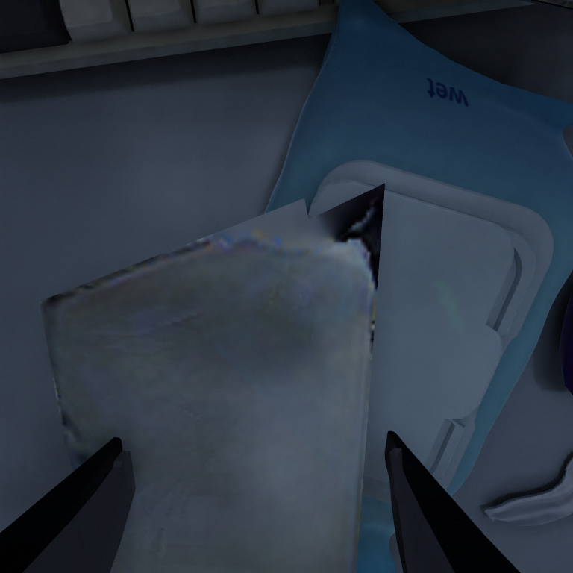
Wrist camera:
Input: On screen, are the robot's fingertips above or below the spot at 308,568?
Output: above
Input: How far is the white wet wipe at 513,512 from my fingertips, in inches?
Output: 7.1
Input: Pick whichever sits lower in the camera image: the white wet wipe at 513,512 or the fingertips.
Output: the white wet wipe at 513,512
